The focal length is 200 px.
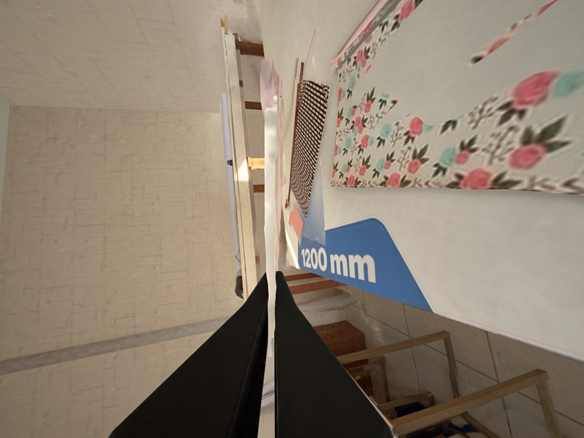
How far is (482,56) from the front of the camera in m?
0.085

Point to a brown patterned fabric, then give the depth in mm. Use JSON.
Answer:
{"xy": [314, 108], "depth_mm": 265}

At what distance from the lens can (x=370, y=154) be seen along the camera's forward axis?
16.0 centimetres

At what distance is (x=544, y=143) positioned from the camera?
0.228ft

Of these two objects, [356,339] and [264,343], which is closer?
[264,343]

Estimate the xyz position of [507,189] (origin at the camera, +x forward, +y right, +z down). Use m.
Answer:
(0.079, 0.086, -0.012)

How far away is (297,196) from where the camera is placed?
0.374 m

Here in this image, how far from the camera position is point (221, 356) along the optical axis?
4.8 centimetres

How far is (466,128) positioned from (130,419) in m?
0.146

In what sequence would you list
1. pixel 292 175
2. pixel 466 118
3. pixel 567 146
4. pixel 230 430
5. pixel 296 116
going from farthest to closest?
pixel 292 175, pixel 296 116, pixel 466 118, pixel 567 146, pixel 230 430

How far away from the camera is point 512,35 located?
7.6cm

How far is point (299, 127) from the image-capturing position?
0.327 m

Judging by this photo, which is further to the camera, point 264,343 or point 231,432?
point 264,343

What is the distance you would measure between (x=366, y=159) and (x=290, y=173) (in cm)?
25.5

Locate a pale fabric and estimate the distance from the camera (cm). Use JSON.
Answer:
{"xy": [273, 126], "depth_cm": 3.9}

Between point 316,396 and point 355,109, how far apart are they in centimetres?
19.9

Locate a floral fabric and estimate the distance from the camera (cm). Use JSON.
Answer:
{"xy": [534, 127], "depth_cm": 7.2}

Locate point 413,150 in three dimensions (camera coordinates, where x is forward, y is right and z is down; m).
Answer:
(0.123, 0.074, -0.042)

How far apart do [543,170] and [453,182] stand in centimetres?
3.1

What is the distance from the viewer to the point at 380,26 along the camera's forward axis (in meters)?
0.140
